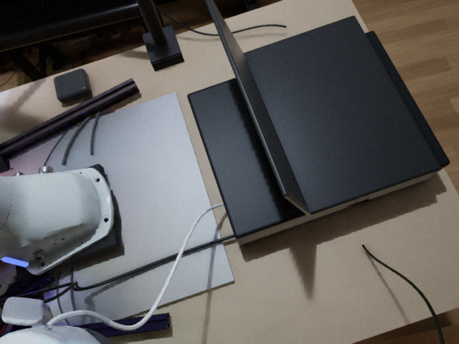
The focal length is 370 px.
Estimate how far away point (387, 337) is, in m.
1.267
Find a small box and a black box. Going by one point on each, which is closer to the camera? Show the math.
Small box: pixel (65, 90), depth ~ 79.0 cm
Black box: pixel (305, 117), depth ~ 63.8 cm
Depths: 63.8 < 79.0
Closer: black box
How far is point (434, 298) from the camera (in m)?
0.627
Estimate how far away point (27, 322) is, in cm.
30.5
